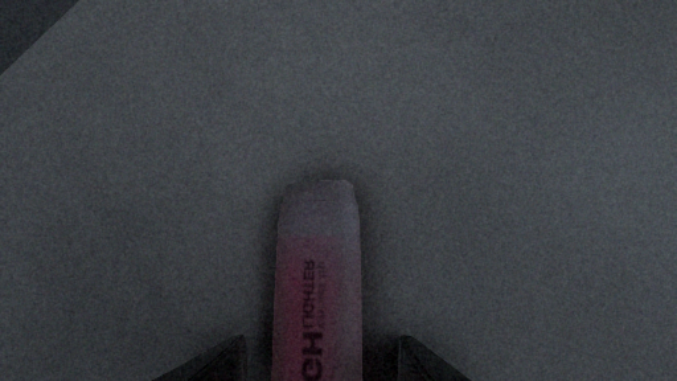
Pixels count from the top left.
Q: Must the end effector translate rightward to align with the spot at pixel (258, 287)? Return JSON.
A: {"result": false}
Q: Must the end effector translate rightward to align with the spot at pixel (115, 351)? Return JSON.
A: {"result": false}
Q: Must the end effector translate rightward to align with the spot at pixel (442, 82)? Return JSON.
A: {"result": true}
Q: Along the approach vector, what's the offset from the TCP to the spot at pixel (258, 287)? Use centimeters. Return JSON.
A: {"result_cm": 1.7}
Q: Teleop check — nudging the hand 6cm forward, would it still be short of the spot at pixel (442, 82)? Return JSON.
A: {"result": false}
